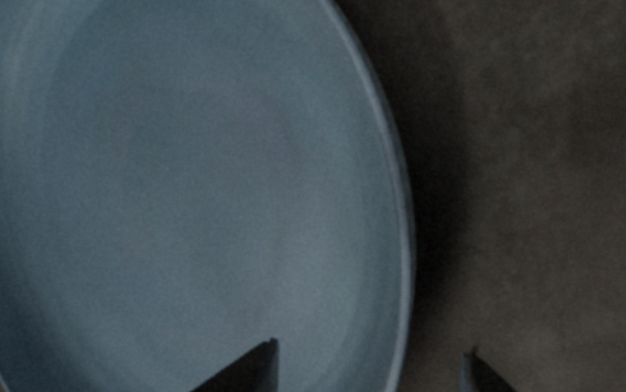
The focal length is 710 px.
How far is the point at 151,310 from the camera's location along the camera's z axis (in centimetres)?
25.4

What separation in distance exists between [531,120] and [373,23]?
0.050m

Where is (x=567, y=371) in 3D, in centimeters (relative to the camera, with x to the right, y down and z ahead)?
(6.2, 4.3, 17.1)

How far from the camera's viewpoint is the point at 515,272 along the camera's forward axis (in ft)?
0.571

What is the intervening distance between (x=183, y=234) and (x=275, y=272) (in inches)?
1.52

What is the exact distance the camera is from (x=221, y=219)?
226 millimetres

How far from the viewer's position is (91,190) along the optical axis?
10.27 inches

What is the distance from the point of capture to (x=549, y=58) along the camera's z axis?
159mm

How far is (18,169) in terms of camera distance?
0.917 ft

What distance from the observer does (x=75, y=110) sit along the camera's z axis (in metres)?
0.258

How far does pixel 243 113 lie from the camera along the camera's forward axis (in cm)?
21.2

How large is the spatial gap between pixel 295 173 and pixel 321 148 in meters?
0.012

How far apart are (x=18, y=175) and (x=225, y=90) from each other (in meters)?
0.108

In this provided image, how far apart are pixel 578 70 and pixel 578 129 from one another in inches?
0.53

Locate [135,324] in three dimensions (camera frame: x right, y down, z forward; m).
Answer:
(-0.061, 0.045, 0.260)

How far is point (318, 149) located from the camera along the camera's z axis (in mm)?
198

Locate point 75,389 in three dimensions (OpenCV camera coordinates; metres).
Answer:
(-0.085, 0.070, 0.274)
